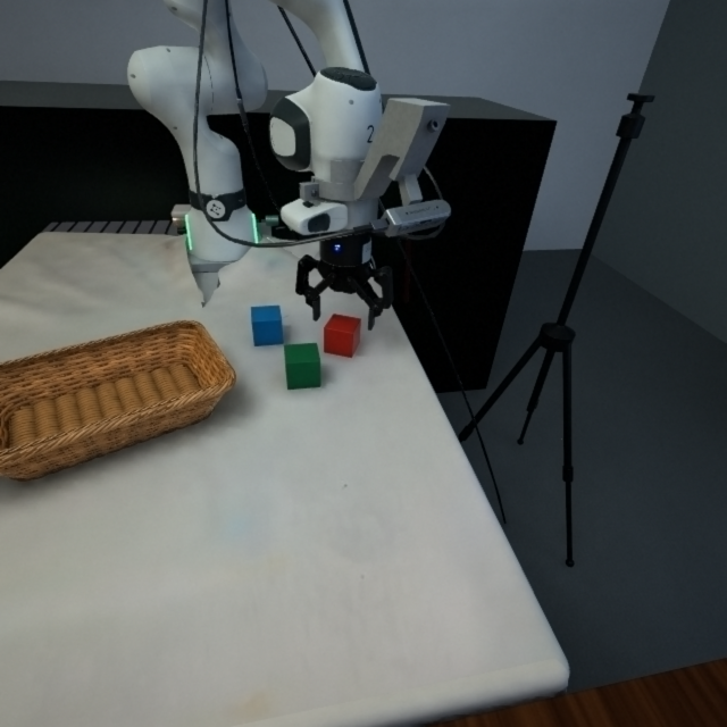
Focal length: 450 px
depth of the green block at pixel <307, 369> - 0.652 metres
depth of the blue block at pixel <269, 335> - 0.748 metres
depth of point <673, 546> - 1.335 metres
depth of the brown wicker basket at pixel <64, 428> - 0.572 metres
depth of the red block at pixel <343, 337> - 0.722 metres
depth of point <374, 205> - 0.603 metres
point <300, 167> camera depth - 0.604 metres
